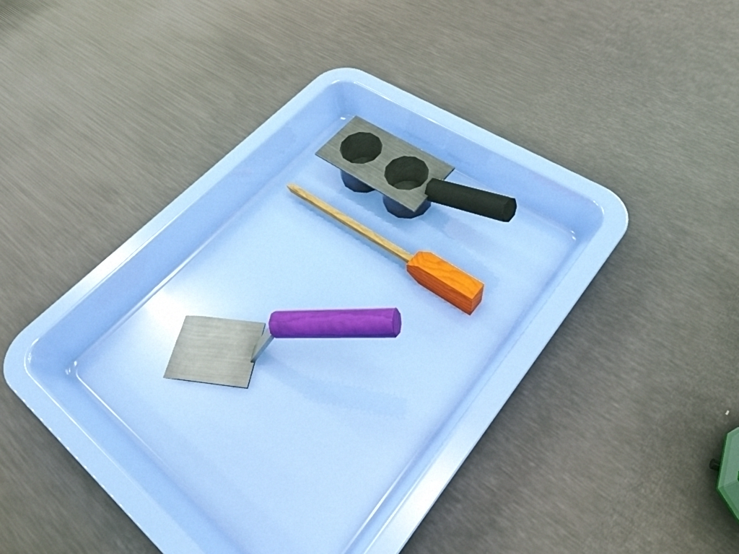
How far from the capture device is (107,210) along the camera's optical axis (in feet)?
1.49

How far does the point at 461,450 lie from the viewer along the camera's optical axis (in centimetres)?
30.3

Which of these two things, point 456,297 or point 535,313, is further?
point 456,297

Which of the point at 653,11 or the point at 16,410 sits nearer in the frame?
the point at 16,410

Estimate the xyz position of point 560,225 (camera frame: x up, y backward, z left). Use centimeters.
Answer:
(3.7, -40.6, -13.5)

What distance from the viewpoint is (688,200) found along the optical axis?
1.350 ft

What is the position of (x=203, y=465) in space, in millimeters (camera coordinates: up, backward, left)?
(-112, -340, 99)

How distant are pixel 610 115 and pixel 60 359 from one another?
1.462 ft

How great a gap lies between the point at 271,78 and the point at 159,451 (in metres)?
0.34

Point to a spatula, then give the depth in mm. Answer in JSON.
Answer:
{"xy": [205, 348], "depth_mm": 378}

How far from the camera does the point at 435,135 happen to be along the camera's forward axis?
435 millimetres

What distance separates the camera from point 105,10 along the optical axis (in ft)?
1.95

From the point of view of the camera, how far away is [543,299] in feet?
1.17

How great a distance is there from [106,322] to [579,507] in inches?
12.57

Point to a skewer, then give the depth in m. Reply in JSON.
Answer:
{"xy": [428, 267], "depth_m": 0.372}

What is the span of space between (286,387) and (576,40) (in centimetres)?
39.6

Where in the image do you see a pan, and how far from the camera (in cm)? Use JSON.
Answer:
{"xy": [369, 160], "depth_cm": 44.8}

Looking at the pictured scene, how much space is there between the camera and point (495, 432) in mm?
338

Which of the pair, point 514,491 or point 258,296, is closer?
point 514,491

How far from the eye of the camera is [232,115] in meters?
0.50
